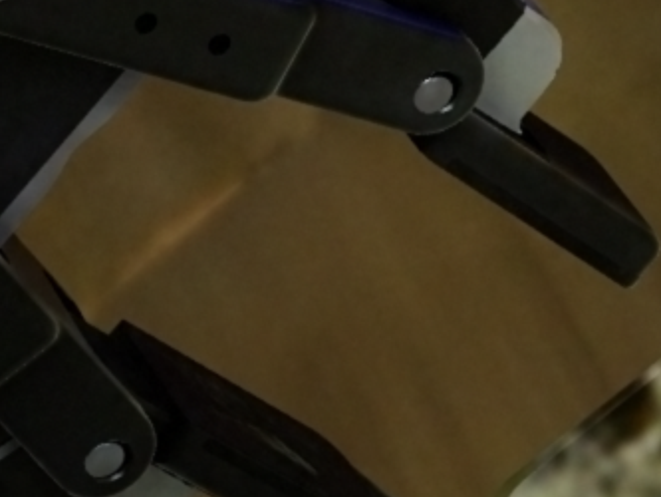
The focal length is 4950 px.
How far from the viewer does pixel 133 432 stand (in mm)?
532

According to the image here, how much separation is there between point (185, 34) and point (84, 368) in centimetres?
4.3

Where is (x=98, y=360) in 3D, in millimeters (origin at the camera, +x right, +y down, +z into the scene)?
(-25, 12, 528)

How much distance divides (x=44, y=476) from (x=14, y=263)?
28mm

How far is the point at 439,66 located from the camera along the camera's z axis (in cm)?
52.0

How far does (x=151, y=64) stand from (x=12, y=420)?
4.6 cm

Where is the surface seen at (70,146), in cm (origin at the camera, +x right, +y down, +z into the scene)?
(-2.7, -1.1, 51.1)

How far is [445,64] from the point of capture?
0.52m

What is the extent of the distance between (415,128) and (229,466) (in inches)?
1.81

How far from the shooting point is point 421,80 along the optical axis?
1.708 feet

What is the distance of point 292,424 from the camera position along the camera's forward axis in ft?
1.87

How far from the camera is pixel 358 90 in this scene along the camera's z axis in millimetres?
518

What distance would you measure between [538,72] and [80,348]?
0.06m

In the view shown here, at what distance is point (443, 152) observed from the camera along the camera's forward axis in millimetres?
531

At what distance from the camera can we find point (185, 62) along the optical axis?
502 millimetres

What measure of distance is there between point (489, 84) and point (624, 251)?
29mm

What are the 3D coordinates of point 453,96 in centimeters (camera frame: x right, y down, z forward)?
(1.3, -1.6, 52.9)

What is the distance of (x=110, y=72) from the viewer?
1.664ft
